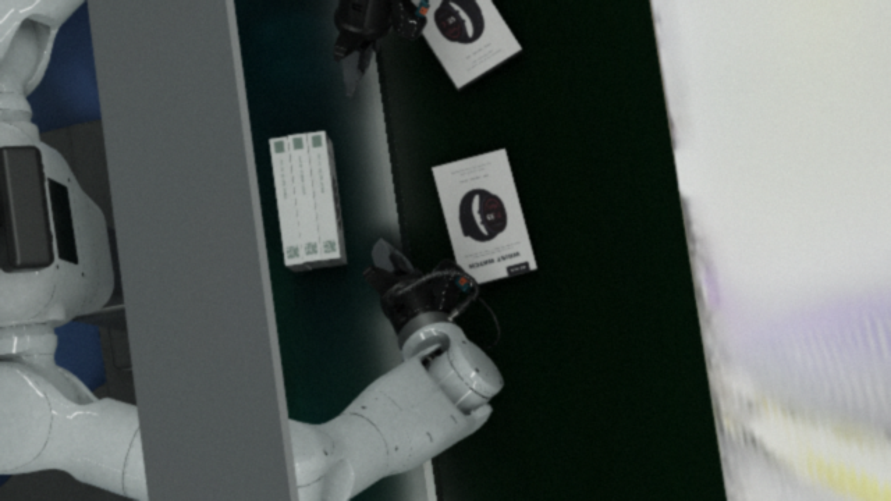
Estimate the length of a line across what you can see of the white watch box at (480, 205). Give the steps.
Physical size ≈ 16.5 cm
Edges: (468, 157), (500, 279)
Apparent size = √((500 - 468)² + (279 - 157)²) = 126 px
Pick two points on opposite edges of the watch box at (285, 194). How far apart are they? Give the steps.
Physical size ≈ 17.1 cm
Edges: (275, 137), (299, 271)
Apparent size = √((299 - 275)² + (271 - 137)²) = 136 px
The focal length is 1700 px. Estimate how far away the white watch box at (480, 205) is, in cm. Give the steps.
Depth = focal length · physical size / apparent size = 1700 · 16.5 / 126 = 222.6 cm
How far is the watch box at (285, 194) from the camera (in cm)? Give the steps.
Depth = focal length · physical size / apparent size = 1700 · 17.1 / 136 = 213.8 cm
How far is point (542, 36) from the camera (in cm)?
224.6
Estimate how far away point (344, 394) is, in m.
2.208
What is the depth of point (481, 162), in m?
2.210
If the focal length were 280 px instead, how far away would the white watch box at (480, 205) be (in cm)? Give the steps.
Depth = focal length · physical size / apparent size = 280 · 16.5 / 126 = 36.7 cm
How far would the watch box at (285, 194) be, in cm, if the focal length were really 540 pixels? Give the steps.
Depth = focal length · physical size / apparent size = 540 · 17.1 / 136 = 67.9 cm
